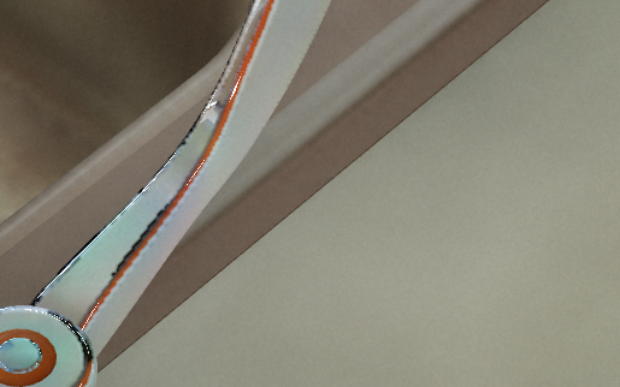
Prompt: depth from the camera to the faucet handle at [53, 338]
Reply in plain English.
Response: Looks like 41.4 centimetres.

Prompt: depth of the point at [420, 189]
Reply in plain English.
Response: Looks like 52.5 centimetres.

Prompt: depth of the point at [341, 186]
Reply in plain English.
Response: Looks like 52.5 centimetres.

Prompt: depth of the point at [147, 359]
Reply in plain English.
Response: Looks like 49.7 centimetres.

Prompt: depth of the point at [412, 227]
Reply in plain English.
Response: Looks like 51.9 centimetres.

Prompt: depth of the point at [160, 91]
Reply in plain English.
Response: Looks like 63.5 centimetres.

